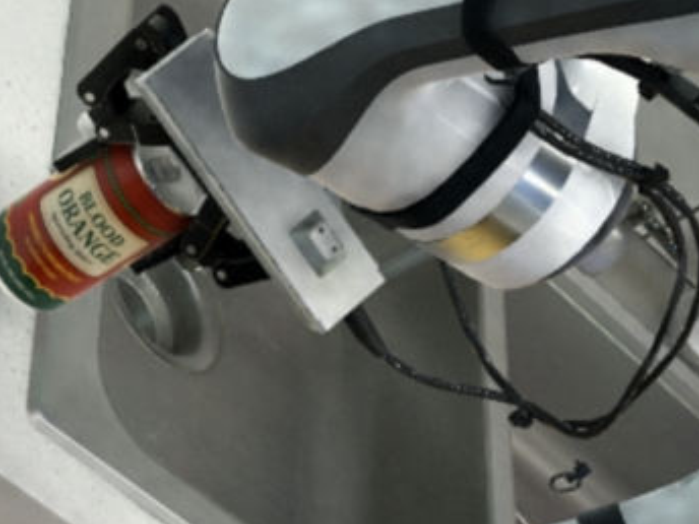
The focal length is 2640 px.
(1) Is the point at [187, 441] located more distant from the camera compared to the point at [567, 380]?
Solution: no
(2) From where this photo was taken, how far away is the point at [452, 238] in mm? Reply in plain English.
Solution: Its depth is about 1036 mm.
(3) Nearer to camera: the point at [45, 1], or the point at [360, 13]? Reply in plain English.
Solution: Going with the point at [360, 13].
